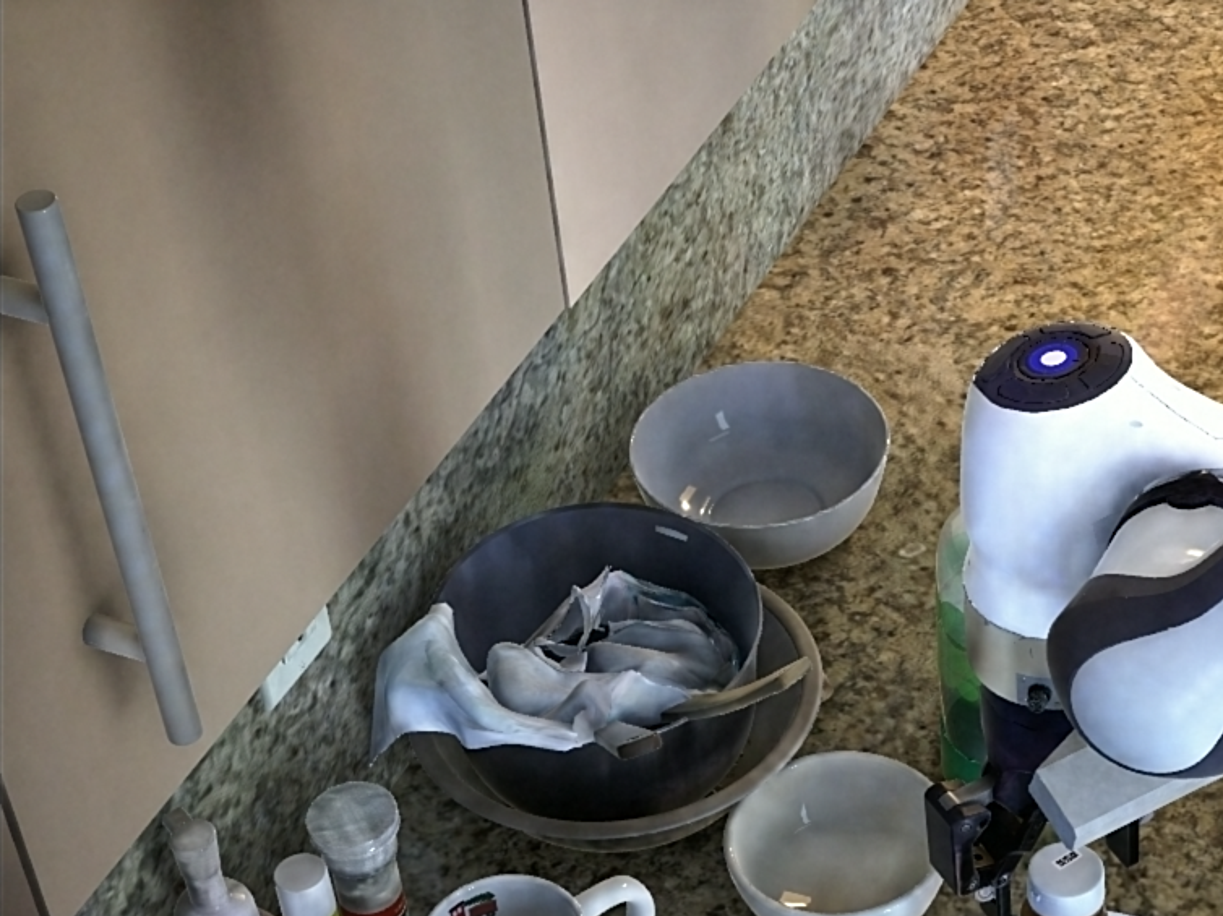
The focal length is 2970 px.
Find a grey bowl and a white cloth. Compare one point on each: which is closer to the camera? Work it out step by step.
Grey bowl: pixel (701, 440), depth ≈ 199.0 cm
White cloth: pixel (673, 631), depth ≈ 175.1 cm
Depths: 175.1 < 199.0
Answer: white cloth
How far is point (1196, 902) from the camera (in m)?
1.701
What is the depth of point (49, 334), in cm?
86.5
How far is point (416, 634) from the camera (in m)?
1.699
